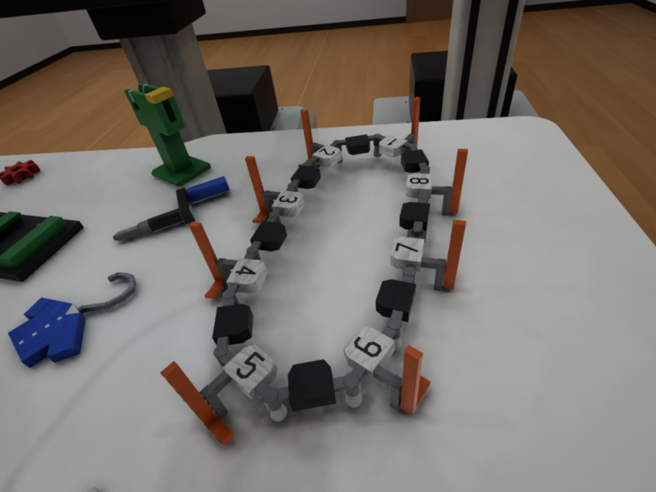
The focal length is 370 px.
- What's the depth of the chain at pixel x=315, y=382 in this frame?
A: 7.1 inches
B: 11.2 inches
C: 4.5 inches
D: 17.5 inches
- A: 7.1 inches
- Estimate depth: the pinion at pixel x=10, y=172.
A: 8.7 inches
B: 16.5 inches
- B: 16.5 inches
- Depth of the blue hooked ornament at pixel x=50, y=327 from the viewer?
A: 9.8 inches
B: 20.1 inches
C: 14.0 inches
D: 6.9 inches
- A: 9.8 inches
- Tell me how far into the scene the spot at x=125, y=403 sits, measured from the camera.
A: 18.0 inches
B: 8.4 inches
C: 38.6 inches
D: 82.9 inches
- B: 8.4 inches
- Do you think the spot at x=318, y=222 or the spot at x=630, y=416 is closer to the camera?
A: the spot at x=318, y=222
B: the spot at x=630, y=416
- B: the spot at x=630, y=416
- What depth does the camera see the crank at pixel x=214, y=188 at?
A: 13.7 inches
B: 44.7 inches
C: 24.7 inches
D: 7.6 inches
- A: 13.7 inches
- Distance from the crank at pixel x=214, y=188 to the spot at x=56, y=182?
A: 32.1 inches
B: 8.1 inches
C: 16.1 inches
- B: 8.1 inches
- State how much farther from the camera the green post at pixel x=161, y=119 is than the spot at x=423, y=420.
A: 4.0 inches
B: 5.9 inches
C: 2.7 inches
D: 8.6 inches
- B: 5.9 inches
